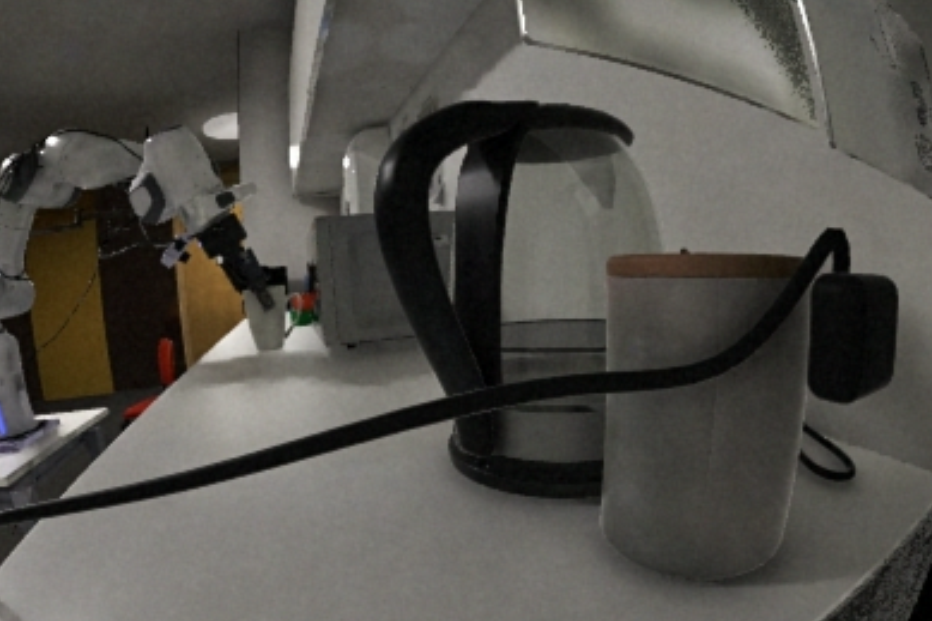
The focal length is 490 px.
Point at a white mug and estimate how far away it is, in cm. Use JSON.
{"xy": [269, 329], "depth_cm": 76.8}
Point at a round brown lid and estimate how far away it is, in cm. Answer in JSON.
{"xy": [703, 262], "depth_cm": 15.5}
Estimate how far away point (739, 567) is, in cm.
16.9
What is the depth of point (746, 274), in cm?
14.9
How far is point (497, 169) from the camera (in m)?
0.26
